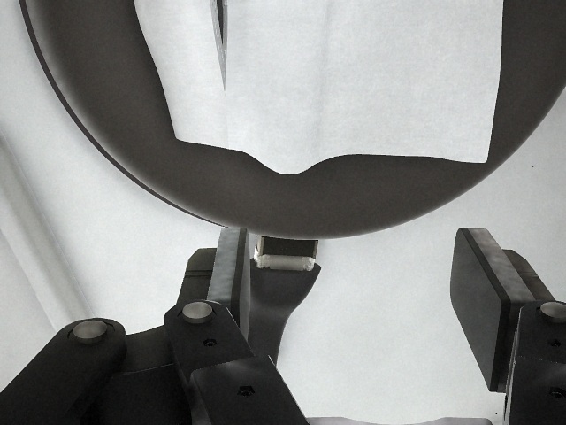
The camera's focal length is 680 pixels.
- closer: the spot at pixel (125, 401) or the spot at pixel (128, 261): spot at pixel (125, 401)
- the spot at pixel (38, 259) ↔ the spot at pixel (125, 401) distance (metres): 0.303
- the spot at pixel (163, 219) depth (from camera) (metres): 0.427
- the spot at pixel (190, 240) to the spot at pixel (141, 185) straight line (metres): 0.062
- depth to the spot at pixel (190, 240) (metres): 0.437
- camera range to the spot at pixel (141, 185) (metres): 0.390
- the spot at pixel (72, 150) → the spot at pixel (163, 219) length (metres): 0.069
